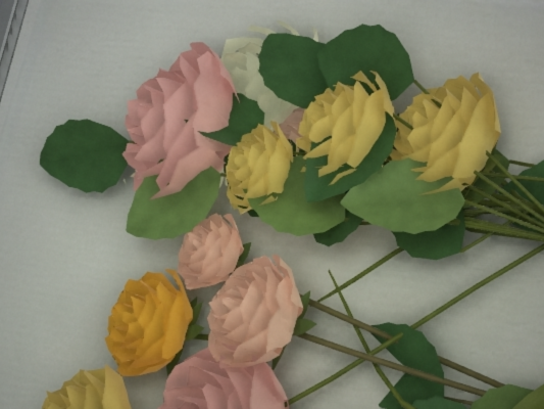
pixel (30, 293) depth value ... 41.6 inches
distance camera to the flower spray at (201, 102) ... 38.7 inches
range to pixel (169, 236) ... 39.0 inches
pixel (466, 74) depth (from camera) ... 39.1 inches
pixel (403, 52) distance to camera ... 37.8 inches
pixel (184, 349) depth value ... 39.7 inches
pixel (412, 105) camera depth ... 37.8 inches
